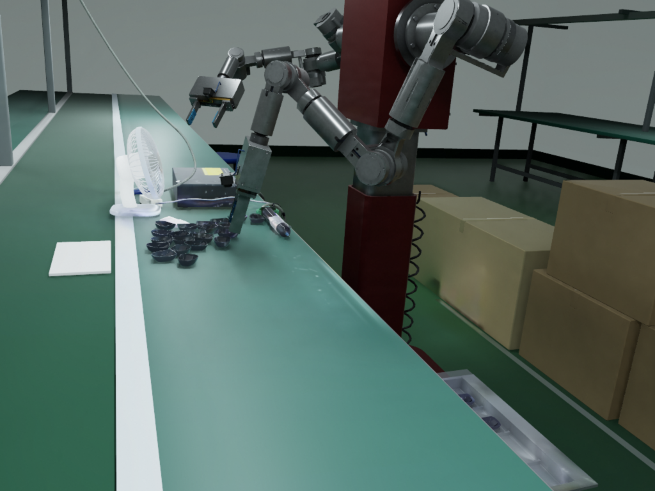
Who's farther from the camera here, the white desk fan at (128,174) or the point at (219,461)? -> white desk fan at (128,174)
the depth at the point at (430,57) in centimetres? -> 105.8
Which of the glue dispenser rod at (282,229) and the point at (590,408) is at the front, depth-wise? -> glue dispenser rod at (282,229)
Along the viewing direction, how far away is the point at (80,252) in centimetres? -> 116.5
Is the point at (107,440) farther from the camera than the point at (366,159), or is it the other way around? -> point at (366,159)
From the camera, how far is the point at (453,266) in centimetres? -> 299.9
